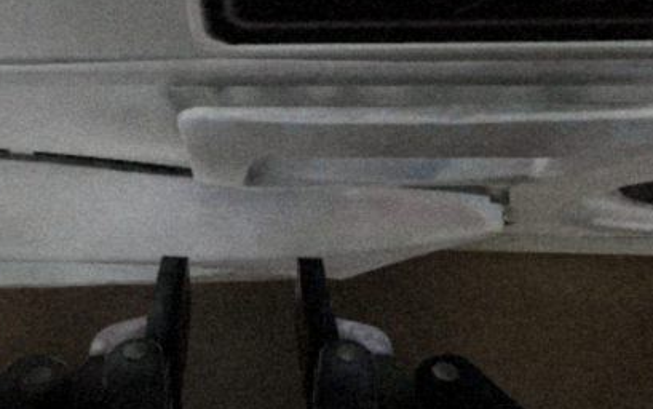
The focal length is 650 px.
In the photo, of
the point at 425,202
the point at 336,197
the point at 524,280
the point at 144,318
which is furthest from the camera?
the point at 524,280

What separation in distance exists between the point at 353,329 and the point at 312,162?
0.319 feet

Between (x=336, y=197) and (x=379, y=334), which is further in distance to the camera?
(x=336, y=197)

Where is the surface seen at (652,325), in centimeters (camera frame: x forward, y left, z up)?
(105.8, -48.9, -18.1)

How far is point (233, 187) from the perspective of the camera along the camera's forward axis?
24.5cm

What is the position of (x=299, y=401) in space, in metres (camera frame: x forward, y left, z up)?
(0.991, 0.043, -0.294)

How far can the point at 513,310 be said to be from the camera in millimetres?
1041

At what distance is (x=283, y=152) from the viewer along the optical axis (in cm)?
19.1

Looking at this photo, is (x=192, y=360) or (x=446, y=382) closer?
(x=446, y=382)

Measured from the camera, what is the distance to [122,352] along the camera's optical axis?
0.132m

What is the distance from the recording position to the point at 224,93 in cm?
17.4

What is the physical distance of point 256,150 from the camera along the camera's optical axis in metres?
0.189

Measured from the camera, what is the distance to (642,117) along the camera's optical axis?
0.548 ft

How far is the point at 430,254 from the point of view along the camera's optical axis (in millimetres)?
1040

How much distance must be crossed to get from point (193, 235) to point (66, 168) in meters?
0.057

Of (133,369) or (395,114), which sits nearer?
(133,369)

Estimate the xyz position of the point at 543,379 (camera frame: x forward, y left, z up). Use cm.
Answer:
(103.2, -32.2, -26.0)

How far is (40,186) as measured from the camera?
0.773 feet

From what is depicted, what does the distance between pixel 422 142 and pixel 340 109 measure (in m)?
0.033

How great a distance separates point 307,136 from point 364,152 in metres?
0.023

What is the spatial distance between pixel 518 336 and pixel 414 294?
0.166 meters

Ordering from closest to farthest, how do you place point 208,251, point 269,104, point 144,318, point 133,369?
point 133,369 → point 144,318 → point 269,104 → point 208,251
